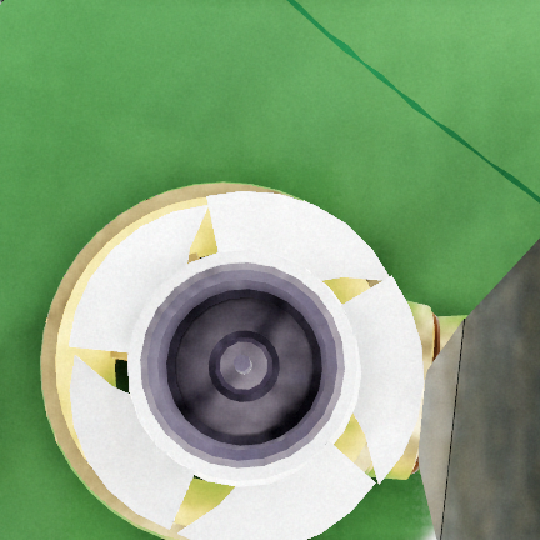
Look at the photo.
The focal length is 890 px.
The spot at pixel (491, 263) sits 6 cm from the gripper's fingertips.
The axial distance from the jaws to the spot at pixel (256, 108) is 6 cm.
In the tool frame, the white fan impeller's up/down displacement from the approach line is 1 cm down.
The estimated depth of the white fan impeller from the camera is 10 cm.
